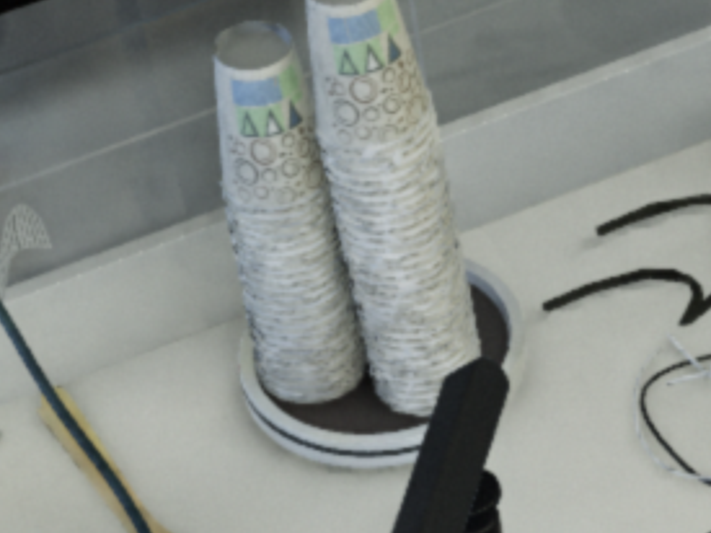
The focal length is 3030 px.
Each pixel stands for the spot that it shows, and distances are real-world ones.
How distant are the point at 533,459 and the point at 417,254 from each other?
8.09 inches

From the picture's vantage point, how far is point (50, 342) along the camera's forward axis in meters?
2.463

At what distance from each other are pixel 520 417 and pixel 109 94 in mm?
410

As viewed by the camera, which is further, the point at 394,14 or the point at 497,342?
the point at 497,342

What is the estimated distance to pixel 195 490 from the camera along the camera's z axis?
2.385 metres

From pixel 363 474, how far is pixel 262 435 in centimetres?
9.7

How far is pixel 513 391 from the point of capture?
239.7cm

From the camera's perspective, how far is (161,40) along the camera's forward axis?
234.1 centimetres

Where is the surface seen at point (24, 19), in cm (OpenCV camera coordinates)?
(-24.9, -18.6, 228.1)

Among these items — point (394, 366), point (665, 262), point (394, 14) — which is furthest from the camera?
point (665, 262)

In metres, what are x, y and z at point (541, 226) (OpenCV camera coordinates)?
(0.156, -0.033, 2.555)

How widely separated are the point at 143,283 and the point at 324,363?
7.14 inches

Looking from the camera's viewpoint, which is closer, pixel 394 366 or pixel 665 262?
pixel 394 366

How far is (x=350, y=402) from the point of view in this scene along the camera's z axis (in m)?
2.404

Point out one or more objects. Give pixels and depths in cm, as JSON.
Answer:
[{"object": "round tray", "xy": [332, 433], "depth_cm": 236.4}, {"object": "power cable", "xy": [29, 231], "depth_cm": 233.6}]

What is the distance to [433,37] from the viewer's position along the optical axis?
244.3 cm

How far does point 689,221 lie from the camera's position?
8.319 ft

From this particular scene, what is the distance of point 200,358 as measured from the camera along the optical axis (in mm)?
2494
